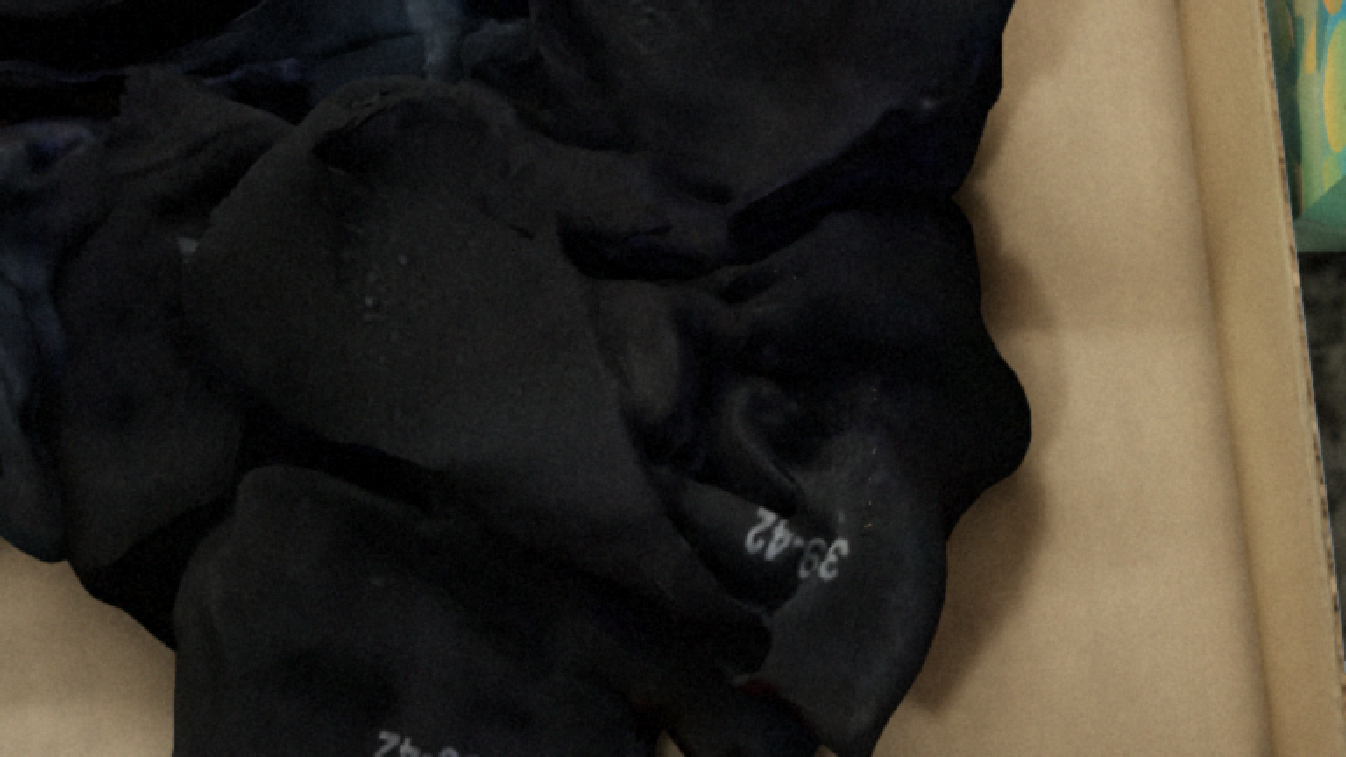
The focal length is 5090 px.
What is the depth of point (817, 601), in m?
0.948
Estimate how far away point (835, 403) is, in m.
0.981
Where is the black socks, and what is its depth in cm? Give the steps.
Position in the image: (645, 424)
Opposite edges: (184, 268), (867, 570)
Size in pixels = sqrt((867 - 184)**2 + (570 - 268)**2) = 747 px
Real size ~ 14.1 cm
Distance from the camera = focal length * real size / size in pixels = 5090 * 14.1 / 747 = 96.1 cm
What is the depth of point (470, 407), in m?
0.957
